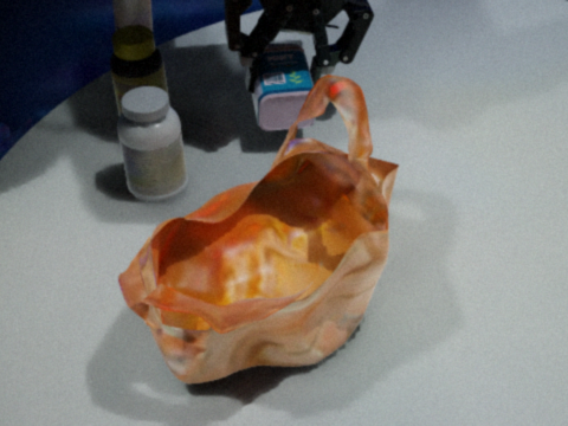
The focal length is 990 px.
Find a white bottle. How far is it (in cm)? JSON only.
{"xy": [161, 175], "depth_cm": 89.8}
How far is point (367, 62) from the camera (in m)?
1.101
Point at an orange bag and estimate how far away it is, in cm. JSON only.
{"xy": [243, 281], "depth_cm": 83.2}
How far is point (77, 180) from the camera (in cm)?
94.1
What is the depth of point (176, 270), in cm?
83.4
